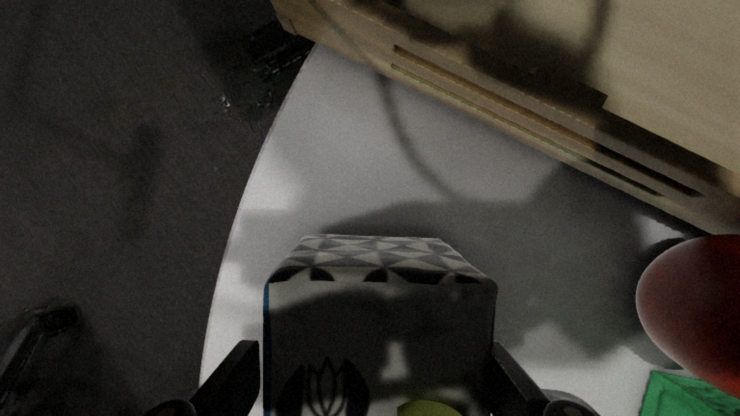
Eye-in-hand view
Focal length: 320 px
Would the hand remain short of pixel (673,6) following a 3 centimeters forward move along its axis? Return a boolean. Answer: True
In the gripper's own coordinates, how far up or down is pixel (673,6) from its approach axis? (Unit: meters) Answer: The gripper's vertical error to pixel (673,6), expressed in its own frame, is 0.165 meters up.
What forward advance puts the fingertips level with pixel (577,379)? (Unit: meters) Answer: 0.052 meters more.
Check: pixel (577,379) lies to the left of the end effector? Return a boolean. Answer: False
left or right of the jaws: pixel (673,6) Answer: Easy: right.
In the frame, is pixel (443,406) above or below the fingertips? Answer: In the frame, pixel (443,406) is below the fingertips.
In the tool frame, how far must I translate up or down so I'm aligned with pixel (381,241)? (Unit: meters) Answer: The TCP, moving up or down in the gripper frame to center on pixel (381,241), needs to go 0.039 meters up.
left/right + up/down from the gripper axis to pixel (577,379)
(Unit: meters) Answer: It's 0.125 meters to the right and 0.049 meters down.
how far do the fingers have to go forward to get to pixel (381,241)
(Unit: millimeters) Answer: About 28 millimeters.
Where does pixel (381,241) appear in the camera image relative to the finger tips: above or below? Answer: In the camera image, pixel (381,241) is above the finger tips.
